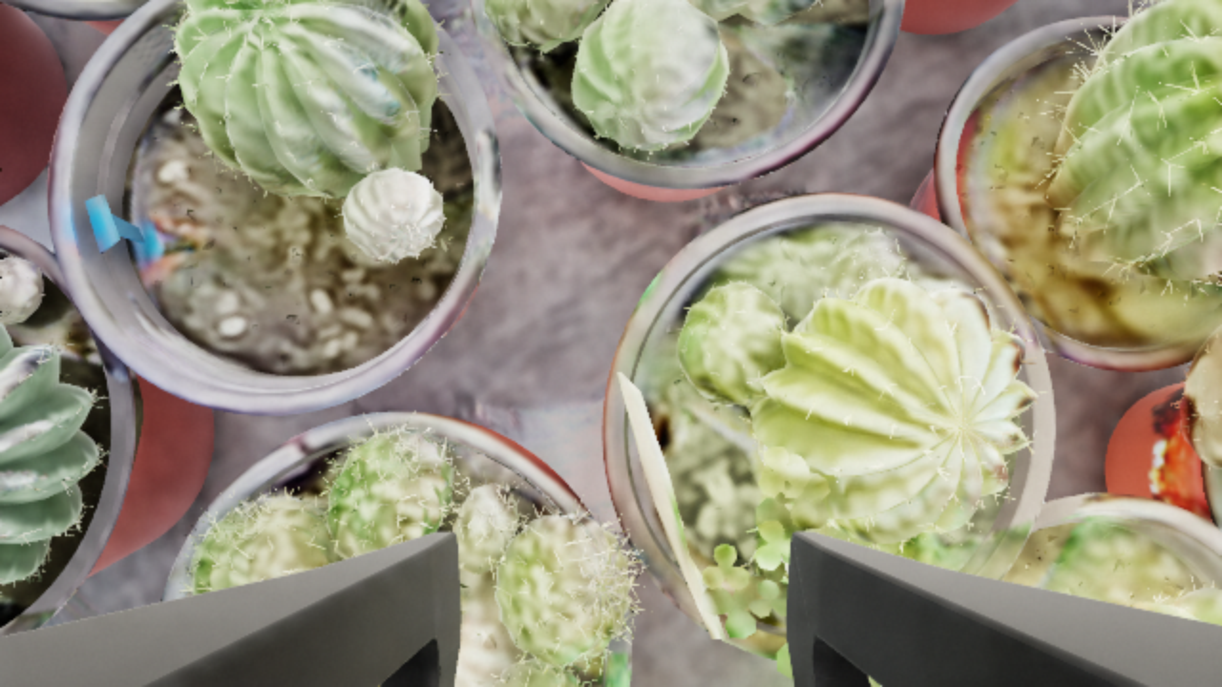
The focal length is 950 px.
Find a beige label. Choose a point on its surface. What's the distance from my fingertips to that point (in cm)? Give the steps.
Where the fingertips would meet: pixel (623, 581), depth ≈ 11.7 cm
Beige label: pixel (650, 455), depth ≈ 21.7 cm
Forward = object depth − fingertip depth = 21.7 − 11.7 = 10.0 cm
Right of the fingertips ≈ 0.7 cm
Down from the fingertips ≈ -0.4 cm
Straight-line distance = √(forward² + right² + down²) = √(10.0² + 0.7² + (-0.4)²) = 10.0 cm
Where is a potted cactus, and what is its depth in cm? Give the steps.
Pixel: (201, 163)
Edge pixels: (48, 208), (499, 208)
Apparent span = 499 − 48 = 451 px
Actual span ≈ 11.5 cm
Distance = focal length × actual span ÷ apparent span = 950 × 11.5 ÷ 451 = 24.2 cm
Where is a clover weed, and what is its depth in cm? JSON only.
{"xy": [774, 525], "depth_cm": 19.1}
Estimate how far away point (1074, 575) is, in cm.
26.4
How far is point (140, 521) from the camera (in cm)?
27.9
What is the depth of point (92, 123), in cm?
24.8
